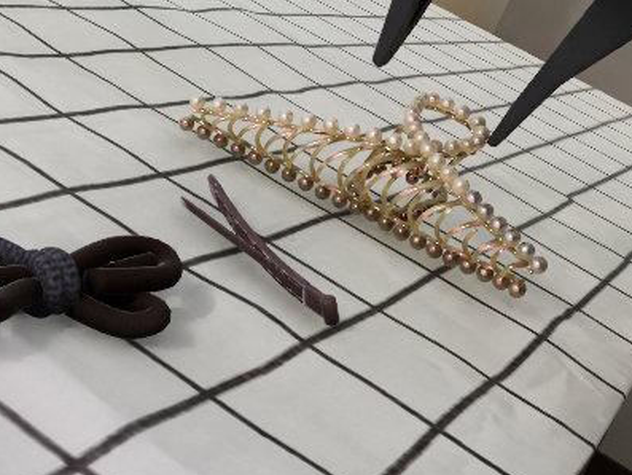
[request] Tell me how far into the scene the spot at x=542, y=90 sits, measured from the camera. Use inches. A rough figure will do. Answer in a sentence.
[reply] The picture puts the spot at x=542, y=90 at a depth of 14 inches.
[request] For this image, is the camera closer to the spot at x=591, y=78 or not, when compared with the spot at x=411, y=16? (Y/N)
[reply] N
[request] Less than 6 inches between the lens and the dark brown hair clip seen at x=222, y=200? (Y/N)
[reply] N
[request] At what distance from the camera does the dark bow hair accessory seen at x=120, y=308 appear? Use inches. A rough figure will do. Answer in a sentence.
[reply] The distance between the lens and the dark bow hair accessory seen at x=120, y=308 is 10 inches.
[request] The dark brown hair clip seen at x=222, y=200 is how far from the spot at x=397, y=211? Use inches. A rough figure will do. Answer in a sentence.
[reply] Going straight from the spot at x=397, y=211 to the dark brown hair clip seen at x=222, y=200 covers 3 inches.
